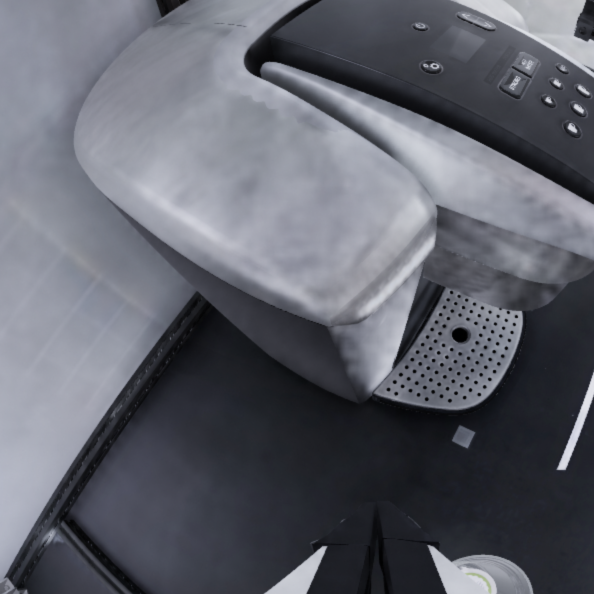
1. Is the surface at (x=251, y=531) located more distant from the camera compared to the surface at (x=408, y=563)? Return a boolean.
True
2. I'd like the distance from the camera to the perforated tray at (x=455, y=403).
The perforated tray at (x=455, y=403) appears at a camera distance of 352 millimeters.
3. does the surface at (x=316, y=479) sit further than 530 millimeters away from the lens
Return a boolean.
False
4. Checking: how far is the surface at (x=63, y=498) from my camera right now?
In camera coordinates, the surface at (x=63, y=498) has a depth of 384 millimeters.
5. Find the distance between the surface at (x=206, y=505) and the camera.
The distance between the lens and the surface at (x=206, y=505) is 383 millimeters.
6. depth of the surface at (x=45, y=559)
The surface at (x=45, y=559) is at a depth of 374 millimeters.
